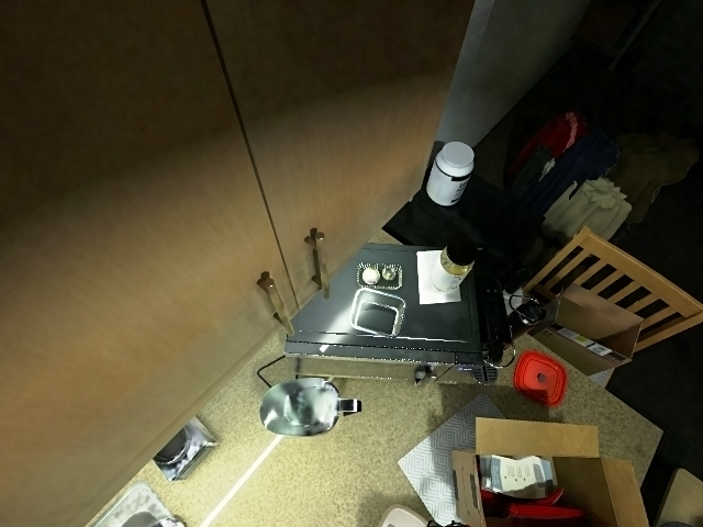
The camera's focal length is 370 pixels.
Query: Give me the range from the camera to the chair at (670, 296). Give it in mm.
Result: 1191 mm
Query: The clear glass food container at (389, 311) or the large white tub at (444, 188), farther from camera?
Result: The large white tub
Query: In terms of distance to the camera, which is greater: point (292, 14) or point (662, 376)?
Result: Point (662, 376)
Query: Could you estimate how far point (645, 441) is from the camera (mm)?
Result: 1136 mm
Query: How much further away from here is point (476, 71) than point (85, 358) (mm)?
Result: 1235 mm
Query: Estimate the distance between the camera and point (218, 408). Give it in mm.
Result: 1157 mm
Query: I want to know how far point (646, 479) is from the camera. Give it in mm.
Result: 1828 mm
Query: How far is it from the clear glass food container at (389, 311) over to point (218, 408) (mm)?
Result: 640 mm
